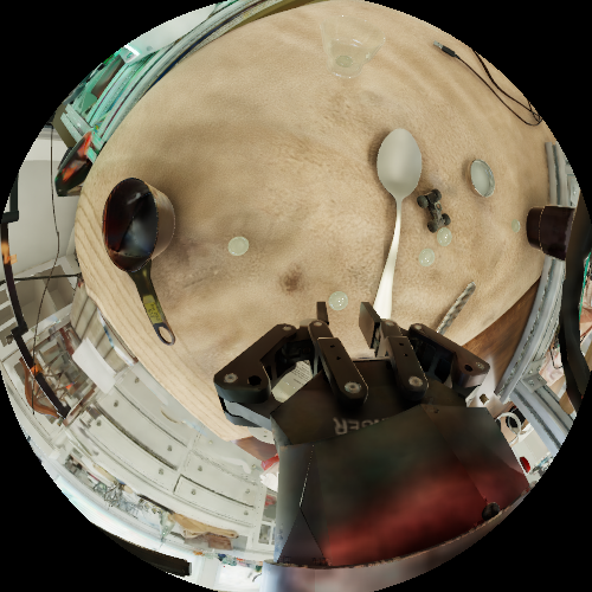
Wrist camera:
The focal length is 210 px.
Next: depth of the drawer @ [114, 412] minus depth of the metal spoon @ [396, 149]. (Unit: centimeters) Number only.
=> 63.9
depth of the black small pan @ [152, 214]
(Unit: centimeters) Number only.
=> 17.2
What's the camera depth reading for the small clear cup @ [336, 68]? (Unit: centimeters) Number only.
=> 10.6
